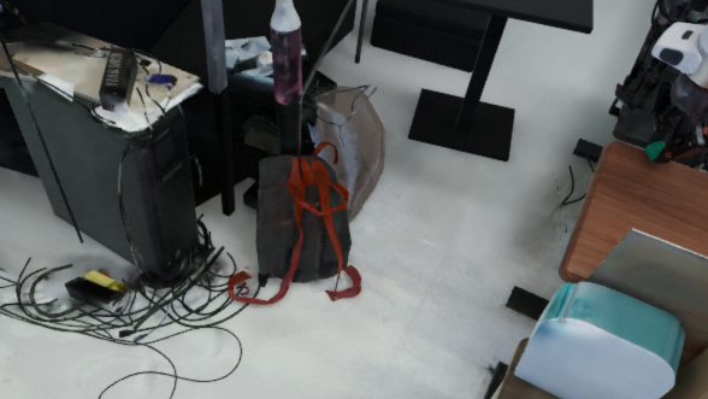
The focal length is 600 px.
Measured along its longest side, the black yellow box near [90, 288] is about fifteen centimetres.
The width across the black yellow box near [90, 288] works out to ten centimetres.
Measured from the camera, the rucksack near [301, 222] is one hundred seventy centimetres away.
